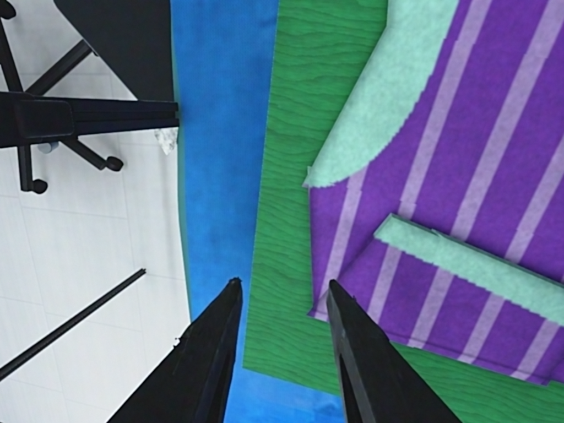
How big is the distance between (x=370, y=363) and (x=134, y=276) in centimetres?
126.9

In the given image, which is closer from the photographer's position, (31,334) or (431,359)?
(431,359)

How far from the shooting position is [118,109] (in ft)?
0.66

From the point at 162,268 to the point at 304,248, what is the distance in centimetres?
117.7

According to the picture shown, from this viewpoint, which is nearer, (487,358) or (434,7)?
(434,7)

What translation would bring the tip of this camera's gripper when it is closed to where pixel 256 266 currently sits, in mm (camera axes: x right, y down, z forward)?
(-15, 5, 70)

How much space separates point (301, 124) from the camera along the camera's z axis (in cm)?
16.3

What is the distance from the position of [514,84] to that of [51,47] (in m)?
1.38

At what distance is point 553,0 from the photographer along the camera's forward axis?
12.4 centimetres

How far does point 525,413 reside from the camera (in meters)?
0.18

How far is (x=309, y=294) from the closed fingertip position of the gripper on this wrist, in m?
0.07

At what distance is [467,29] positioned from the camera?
13.2cm

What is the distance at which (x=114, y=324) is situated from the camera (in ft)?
4.57

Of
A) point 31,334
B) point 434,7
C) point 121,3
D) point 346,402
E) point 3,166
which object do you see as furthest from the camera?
point 31,334

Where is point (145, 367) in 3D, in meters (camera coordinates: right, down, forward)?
(-0.595, 0.679, 1.423)

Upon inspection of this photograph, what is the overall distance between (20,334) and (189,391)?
200.7cm

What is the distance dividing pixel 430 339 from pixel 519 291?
0.158ft

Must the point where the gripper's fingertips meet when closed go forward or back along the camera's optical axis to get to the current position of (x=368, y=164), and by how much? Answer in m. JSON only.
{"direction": "forward", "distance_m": 0.034}

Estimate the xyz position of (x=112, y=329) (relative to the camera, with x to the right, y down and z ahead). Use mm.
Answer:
(-729, 506, 1403)

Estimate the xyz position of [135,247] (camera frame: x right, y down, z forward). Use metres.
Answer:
(-0.561, 0.136, 1.246)

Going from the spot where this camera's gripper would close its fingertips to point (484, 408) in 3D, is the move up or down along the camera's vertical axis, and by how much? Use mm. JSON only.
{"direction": "down", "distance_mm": 84}

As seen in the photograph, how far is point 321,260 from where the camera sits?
0.18 meters

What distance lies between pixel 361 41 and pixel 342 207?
0.08 meters

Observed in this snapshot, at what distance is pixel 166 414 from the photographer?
7.1 centimetres

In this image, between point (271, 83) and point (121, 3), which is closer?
point (271, 83)

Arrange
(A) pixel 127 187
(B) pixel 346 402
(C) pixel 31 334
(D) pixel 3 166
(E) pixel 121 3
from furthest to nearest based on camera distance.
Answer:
(C) pixel 31 334 > (D) pixel 3 166 > (A) pixel 127 187 > (E) pixel 121 3 > (B) pixel 346 402

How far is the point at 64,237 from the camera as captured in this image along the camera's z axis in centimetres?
131.6
